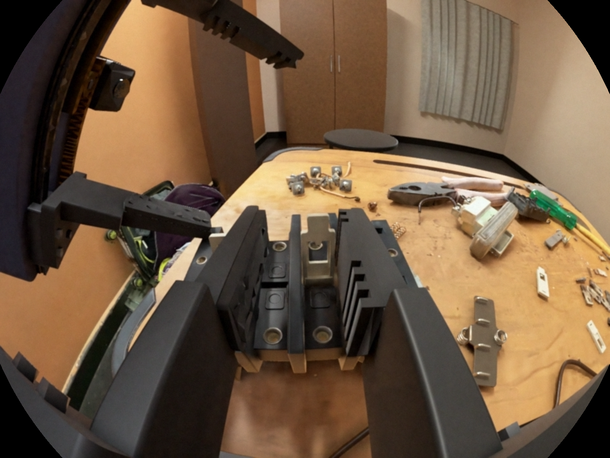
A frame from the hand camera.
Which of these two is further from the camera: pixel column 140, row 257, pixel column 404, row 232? pixel column 140, row 257
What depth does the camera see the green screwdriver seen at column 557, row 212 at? 178 millimeters
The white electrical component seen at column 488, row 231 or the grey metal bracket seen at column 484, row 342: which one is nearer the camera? the grey metal bracket
